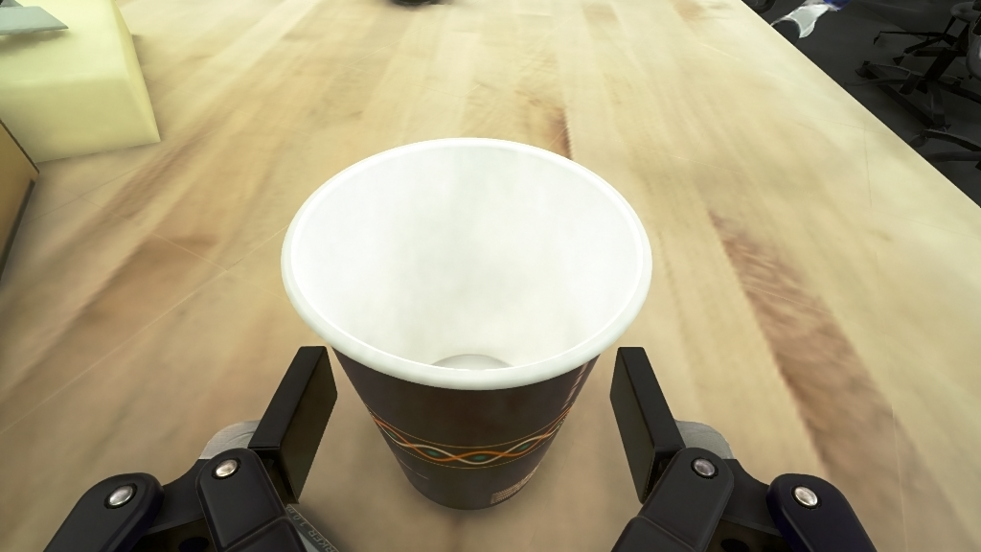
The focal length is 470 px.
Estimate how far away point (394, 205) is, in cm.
14.9
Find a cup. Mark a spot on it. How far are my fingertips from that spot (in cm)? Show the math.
Where the fingertips would meet: at (474, 342), depth ≈ 15.3 cm
Cup: at (484, 378), depth ≈ 8.5 cm
Forward = object depth - fingertip depth = 8.5 - 15.3 = -6.8 cm
Right of the fingertips ≈ 0.4 cm
Down from the fingertips ≈ -0.3 cm
Straight-line distance = √(forward² + right² + down²) = √((-6.8)² + 0.4² + (-0.3)²) = 6.8 cm
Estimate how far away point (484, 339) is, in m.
0.200
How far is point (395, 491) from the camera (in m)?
0.174
